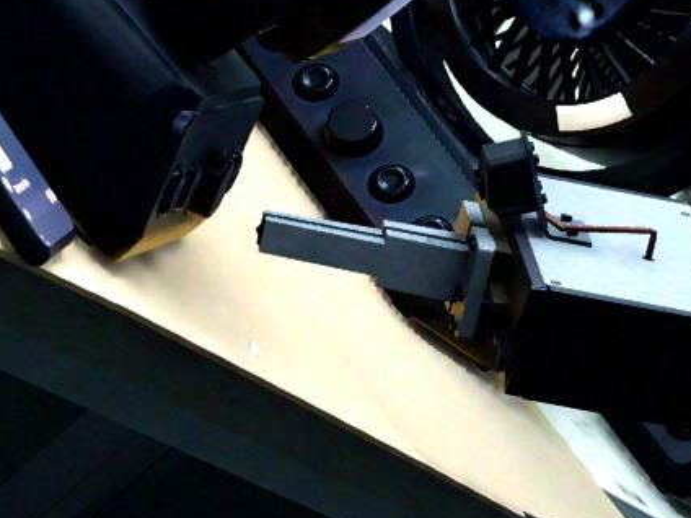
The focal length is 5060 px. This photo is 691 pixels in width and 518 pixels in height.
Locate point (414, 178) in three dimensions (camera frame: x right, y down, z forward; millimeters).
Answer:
(33, -39, 2420)

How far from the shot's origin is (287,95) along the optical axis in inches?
96.51

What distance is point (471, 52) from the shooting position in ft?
8.017

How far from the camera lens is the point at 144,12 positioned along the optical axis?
1944mm

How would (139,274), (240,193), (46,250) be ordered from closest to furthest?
1. (46,250)
2. (139,274)
3. (240,193)

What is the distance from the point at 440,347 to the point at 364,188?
86 mm

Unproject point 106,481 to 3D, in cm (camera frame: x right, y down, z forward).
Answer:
(-17.1, 16.0, 362.9)

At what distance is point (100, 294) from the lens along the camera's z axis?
1867 millimetres

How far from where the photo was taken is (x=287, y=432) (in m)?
2.108

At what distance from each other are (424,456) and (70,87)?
0.353 metres

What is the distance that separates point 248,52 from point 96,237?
22.77 inches

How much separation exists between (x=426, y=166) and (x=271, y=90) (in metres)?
0.089

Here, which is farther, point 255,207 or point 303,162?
point 303,162

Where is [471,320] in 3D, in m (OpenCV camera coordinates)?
(0.048, 0.023, 1.907)

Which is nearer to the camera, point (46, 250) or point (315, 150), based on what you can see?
point (46, 250)

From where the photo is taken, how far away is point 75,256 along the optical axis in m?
1.879

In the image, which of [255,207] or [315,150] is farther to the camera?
[315,150]

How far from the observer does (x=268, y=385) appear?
201.6 centimetres

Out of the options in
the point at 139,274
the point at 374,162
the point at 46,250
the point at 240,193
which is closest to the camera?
the point at 46,250

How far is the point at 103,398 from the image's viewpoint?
6.831 ft

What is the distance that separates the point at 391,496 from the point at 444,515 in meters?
0.062

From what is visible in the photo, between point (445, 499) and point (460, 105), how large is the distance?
0.903ft

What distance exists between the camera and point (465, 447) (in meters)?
2.285
